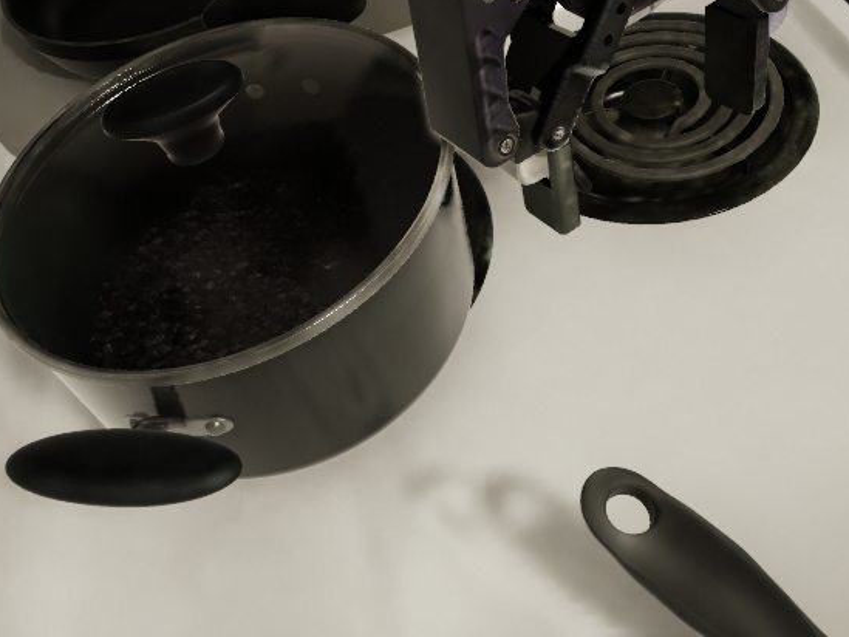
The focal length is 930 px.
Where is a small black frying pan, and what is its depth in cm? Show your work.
Pixel: (690, 546)
Opposite edges: (665, 605), (726, 534)
Size in pixels = √((726 − 665)² + (605 − 534)²) = 94 px
Physical size ≈ 3.2 cm
Distance from the camera = focal length × physical size / size in pixels = 930 × 3.2 / 94 = 31.7 cm
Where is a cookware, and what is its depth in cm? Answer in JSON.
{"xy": [218, 249], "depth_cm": 38.6}
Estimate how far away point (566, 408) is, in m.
0.460
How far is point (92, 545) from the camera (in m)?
0.471
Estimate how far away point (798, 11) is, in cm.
59.6
